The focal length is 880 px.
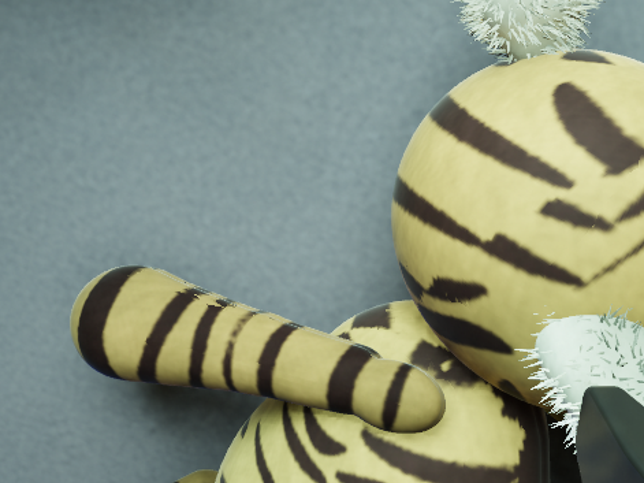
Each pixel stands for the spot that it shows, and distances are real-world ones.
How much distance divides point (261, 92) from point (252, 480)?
10.1 centimetres

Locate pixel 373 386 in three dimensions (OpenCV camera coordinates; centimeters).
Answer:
(1.1, 3.0, 18.6)

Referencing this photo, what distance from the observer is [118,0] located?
233 mm

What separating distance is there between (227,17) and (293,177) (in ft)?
0.15

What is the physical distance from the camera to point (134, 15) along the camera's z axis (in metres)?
0.23

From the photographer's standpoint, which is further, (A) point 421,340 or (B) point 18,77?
(B) point 18,77

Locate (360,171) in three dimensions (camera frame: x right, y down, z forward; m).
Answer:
(0.011, -0.019, 0.244)

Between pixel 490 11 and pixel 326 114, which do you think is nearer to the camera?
pixel 490 11

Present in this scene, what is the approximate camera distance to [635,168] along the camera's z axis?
0.16m

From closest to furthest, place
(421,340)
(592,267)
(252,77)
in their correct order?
(592,267)
(421,340)
(252,77)

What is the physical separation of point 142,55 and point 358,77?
5.9 centimetres

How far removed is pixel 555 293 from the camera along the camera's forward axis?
0.16 meters

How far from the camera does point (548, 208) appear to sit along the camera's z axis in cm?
16.0

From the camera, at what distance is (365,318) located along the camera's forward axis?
0.21 m

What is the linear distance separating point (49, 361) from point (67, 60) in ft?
0.30

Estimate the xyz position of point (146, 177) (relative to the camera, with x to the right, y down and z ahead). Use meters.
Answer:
(-0.049, -0.018, 0.249)

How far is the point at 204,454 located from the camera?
0.908 feet

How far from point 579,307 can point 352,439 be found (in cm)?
6.1

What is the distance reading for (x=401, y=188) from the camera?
190mm

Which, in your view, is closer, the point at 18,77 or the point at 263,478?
the point at 263,478

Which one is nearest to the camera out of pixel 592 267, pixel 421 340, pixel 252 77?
pixel 592 267

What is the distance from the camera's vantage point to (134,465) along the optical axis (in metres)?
0.28
